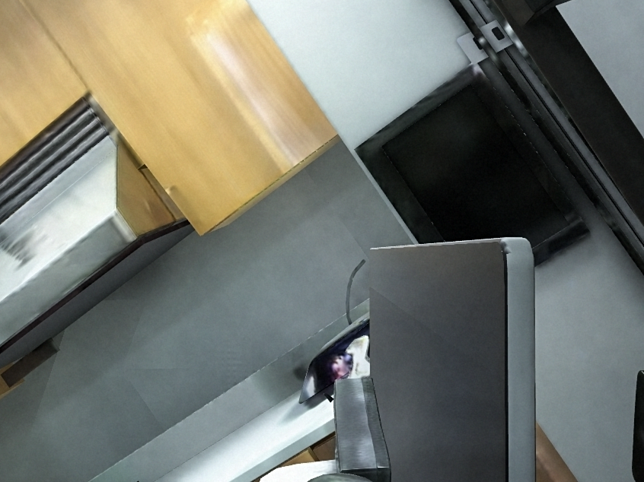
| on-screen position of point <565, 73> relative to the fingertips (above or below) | Above. |
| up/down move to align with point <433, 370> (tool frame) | 1.8 centimeters down. |
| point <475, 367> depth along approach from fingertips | 0.9 centimeters. |
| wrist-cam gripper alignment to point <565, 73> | 11.8 centimeters to the right, 3.1 centimeters up. |
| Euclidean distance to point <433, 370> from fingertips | 6.7 centimeters. |
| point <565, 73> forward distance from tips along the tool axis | 39.3 centimeters. |
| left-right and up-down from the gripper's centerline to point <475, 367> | 0.3 centimeters to the left, 0.7 centimeters up. |
